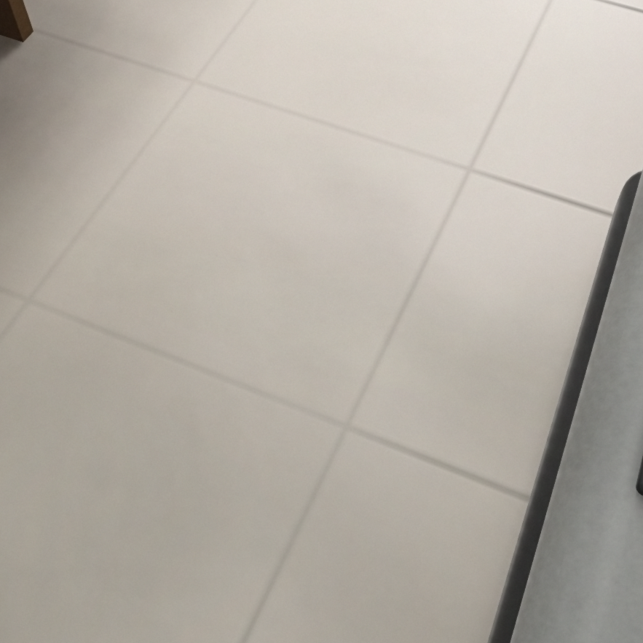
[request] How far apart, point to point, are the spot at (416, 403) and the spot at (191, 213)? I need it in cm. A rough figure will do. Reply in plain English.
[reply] Measured point to point, the spot at (416, 403) and the spot at (191, 213) are 28 centimeters apart.
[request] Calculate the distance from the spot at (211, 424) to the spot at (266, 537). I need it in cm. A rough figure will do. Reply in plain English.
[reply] The straight-line distance between the spot at (211, 424) and the spot at (266, 537) is 10 centimeters.
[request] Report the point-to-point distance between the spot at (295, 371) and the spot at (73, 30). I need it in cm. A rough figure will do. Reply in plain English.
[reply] Straight-line distance, the spot at (295, 371) to the spot at (73, 30): 49 centimeters.
